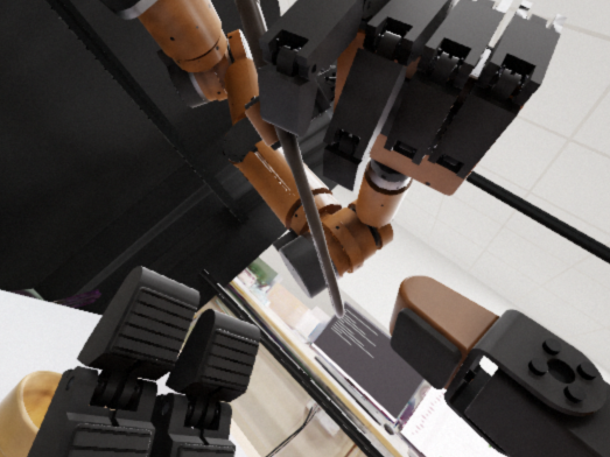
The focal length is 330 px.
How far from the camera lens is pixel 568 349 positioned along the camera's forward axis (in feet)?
0.28

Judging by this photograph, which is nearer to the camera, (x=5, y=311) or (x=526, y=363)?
(x=526, y=363)

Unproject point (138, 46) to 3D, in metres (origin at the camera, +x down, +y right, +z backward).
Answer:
(-0.604, -0.549, -1.096)

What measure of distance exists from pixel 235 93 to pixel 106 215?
1.18 meters

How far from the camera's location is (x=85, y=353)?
106 millimetres

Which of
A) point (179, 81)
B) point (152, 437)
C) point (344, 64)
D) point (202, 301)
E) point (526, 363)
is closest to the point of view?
point (526, 363)

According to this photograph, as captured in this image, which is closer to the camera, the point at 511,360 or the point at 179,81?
the point at 511,360

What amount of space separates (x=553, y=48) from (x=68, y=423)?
9.46 inches

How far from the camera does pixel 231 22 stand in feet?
4.04

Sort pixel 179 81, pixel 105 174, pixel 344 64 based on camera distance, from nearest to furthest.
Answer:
pixel 344 64
pixel 179 81
pixel 105 174

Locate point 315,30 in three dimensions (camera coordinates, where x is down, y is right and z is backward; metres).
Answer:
(-0.086, 0.005, -0.142)

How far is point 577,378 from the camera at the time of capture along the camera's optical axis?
0.260 ft

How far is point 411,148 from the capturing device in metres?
0.20

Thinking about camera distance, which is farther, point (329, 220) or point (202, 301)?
point (202, 301)

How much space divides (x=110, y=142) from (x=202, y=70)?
75.7 cm

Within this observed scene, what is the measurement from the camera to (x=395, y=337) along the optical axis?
0.11 m

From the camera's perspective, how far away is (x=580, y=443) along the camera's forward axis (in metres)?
0.07

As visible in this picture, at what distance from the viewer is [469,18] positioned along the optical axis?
16.5 cm

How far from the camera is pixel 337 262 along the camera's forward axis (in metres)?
0.41

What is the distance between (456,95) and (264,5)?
136.6cm

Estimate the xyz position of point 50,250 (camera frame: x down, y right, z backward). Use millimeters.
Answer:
(88, -1070, -1438)

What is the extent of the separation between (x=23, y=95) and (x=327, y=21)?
1.23m

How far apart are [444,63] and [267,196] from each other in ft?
1.18
